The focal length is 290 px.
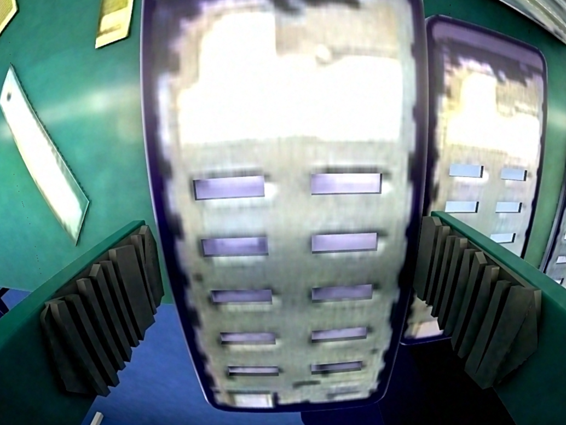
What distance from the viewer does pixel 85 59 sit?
9.7cm

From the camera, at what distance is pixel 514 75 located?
93mm

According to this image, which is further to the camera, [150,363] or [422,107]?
[150,363]

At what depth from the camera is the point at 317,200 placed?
0.075m

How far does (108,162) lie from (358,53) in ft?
0.357

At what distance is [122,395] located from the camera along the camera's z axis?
1.239 m

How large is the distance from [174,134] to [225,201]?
0.023 metres

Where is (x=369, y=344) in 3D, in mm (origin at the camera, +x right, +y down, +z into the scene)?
(30, 46, 90)

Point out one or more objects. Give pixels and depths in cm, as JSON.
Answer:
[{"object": "grey rectangular panel", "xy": [323, 141], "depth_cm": 7.1}, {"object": "small white strip", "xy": [36, 144], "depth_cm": 10.6}]

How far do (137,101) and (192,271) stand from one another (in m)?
0.076

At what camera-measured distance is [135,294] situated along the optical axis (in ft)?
0.202

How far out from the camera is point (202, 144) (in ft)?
0.233

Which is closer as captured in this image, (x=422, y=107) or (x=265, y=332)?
(x=422, y=107)

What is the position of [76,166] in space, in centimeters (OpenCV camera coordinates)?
(-9.7, -2.3, 11.2)

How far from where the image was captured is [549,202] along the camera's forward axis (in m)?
0.115

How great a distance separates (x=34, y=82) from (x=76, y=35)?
0.034m

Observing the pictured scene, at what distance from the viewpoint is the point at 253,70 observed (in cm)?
6.6

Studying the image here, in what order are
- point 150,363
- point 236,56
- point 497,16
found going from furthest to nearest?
point 150,363 > point 497,16 > point 236,56
